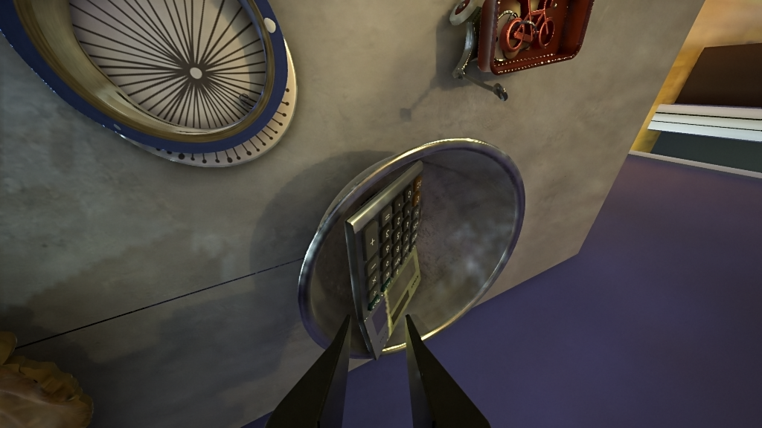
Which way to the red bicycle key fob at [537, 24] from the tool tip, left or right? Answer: Right.
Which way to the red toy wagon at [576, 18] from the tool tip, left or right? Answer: Right.
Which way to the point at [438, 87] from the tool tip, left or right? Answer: Right.
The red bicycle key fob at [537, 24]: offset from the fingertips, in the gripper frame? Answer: 12.1 cm right / 21.2 cm up / 5.4 cm forward.
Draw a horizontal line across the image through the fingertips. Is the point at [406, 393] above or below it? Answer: Below.
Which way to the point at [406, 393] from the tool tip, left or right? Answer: Right.
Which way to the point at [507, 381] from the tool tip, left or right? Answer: Right.
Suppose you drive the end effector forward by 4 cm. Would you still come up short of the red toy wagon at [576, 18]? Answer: Yes.
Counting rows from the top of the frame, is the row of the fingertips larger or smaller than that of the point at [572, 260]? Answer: Larger.
